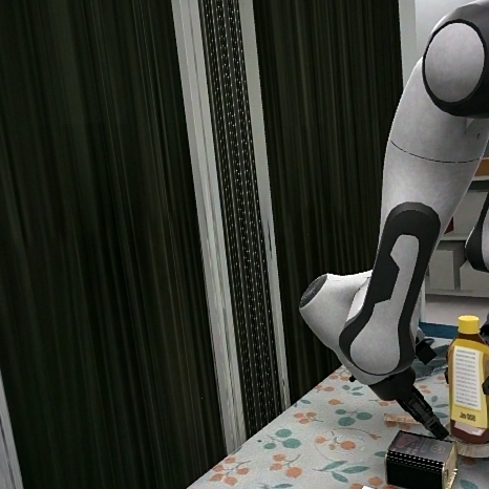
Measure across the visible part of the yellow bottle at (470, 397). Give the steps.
True size ≈ 18.3 cm
Edges: (469, 333), (472, 443)
Size in pixels = sqrt((472 - 469)^2 + (443 - 333)^2) = 110 px
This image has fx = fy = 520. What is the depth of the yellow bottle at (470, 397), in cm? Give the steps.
Distance = focal length * true size / size in pixels = 520 * 18.3 / 110 = 86.5 cm
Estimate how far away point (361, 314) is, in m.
0.677
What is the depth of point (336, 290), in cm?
78.8
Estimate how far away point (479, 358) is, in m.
0.823
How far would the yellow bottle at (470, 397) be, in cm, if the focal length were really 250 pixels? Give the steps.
Distance = focal length * true size / size in pixels = 250 * 18.3 / 110 = 41.6 cm
